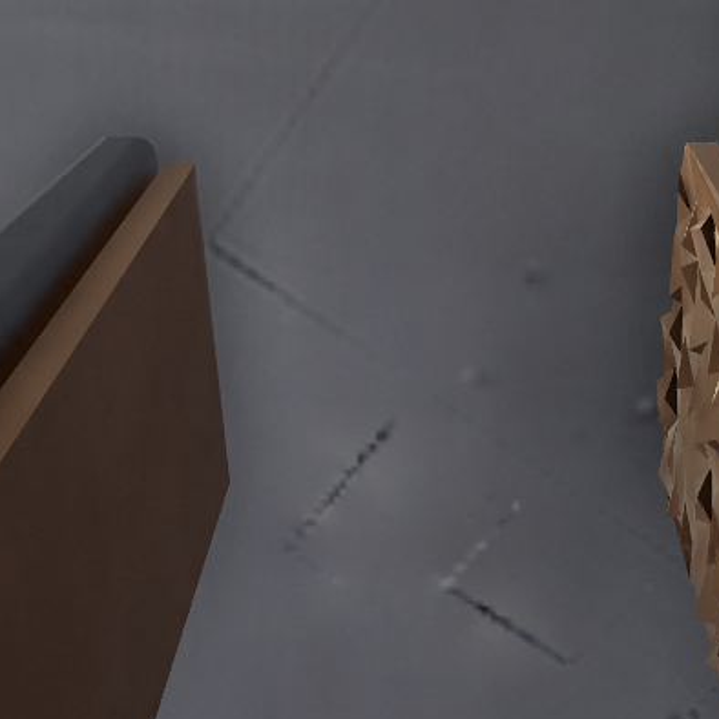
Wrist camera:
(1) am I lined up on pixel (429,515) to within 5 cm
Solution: yep
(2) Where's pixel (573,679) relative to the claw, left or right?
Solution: right
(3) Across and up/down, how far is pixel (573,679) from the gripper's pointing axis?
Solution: right by 1.3 cm, down by 4.6 cm
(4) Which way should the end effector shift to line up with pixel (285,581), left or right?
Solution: left
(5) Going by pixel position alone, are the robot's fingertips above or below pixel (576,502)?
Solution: above
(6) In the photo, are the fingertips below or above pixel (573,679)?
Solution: above
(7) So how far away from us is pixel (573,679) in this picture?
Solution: about 12.2 cm
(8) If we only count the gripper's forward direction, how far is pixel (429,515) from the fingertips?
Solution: about 1.8 cm
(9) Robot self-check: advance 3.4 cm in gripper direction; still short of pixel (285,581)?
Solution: nope
